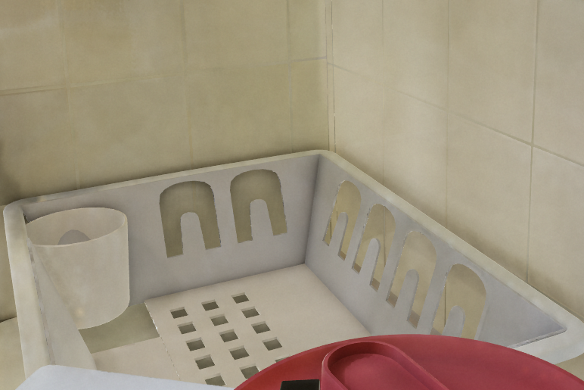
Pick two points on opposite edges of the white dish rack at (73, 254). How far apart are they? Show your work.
Actual size ≈ 34.8 cm
Edge pixels: (12, 288), (482, 253)
Apparent size = √((482 − 12)² + (288 − 253)²) = 471 px
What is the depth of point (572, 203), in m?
0.554
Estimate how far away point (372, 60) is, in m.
0.785
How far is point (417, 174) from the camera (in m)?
0.736
